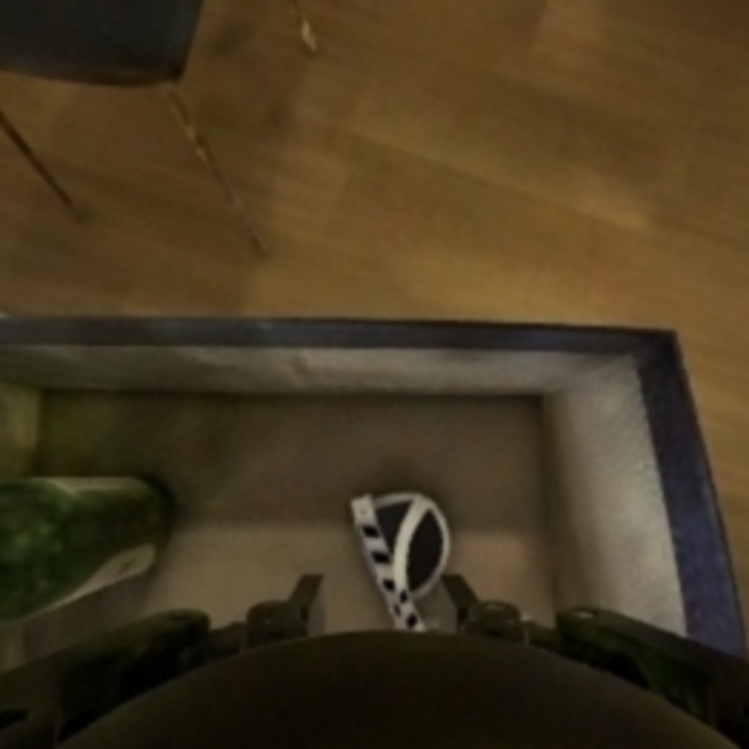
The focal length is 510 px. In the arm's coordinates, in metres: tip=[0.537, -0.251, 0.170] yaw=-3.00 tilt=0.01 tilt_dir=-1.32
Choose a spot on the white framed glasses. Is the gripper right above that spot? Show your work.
White framed glasses: pixel (390, 530)
Where the gripper would land: (382, 559)
Error right in the image ≈ 0.004 m
Error up in the image ≈ 0.012 m
Image right, in the arm's axes = (cos(yaw), sin(yaw)) = (cos(-3.00), sin(-3.00)) = (-0.990, -0.141)
Image up, in the arm's axes = (-sin(yaw), cos(yaw)) = (0.141, -0.990)
Move = error right · image right + error up · image up = 0.004 · (-0.990, -0.141) + 0.012 · (0.141, -0.990) = (-0.002, -0.012) m
New position = tip + move = (0.537, -0.251) + (-0.002, -0.012) = (0.535, -0.263) m
Distance to move = √((-0.002)² + (-0.012)²) = 0.012 m
Lined up (within 0.02 m)? 0.012 < 0.02, so yes
